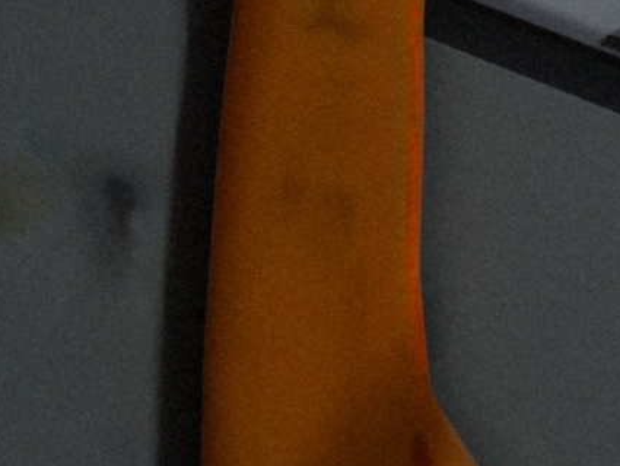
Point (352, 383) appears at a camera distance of 142 mm.
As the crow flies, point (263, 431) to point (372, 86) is 55 mm.
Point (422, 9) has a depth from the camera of 152 mm.
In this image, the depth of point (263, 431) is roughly 142 mm.
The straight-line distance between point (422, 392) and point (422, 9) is 61 mm.
